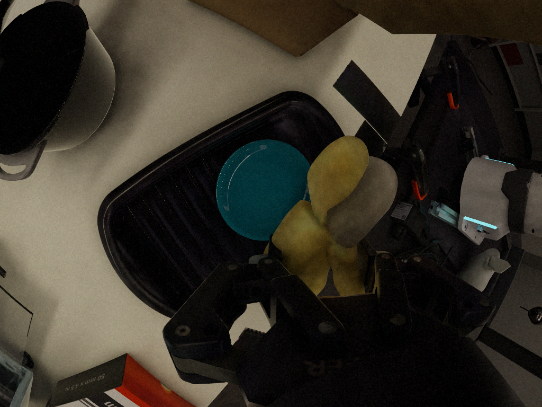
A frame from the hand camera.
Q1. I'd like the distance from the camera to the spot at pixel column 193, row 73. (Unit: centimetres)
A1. Around 20.5 centimetres.

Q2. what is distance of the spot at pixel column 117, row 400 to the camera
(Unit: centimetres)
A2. Around 18.1 centimetres.

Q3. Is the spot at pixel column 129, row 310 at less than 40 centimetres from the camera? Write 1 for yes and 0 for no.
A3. 1

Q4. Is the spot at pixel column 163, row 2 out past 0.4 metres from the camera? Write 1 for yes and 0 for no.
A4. 0

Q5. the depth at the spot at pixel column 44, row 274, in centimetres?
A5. Around 18.5 centimetres.

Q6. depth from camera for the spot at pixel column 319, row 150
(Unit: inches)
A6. Around 9.9 inches.

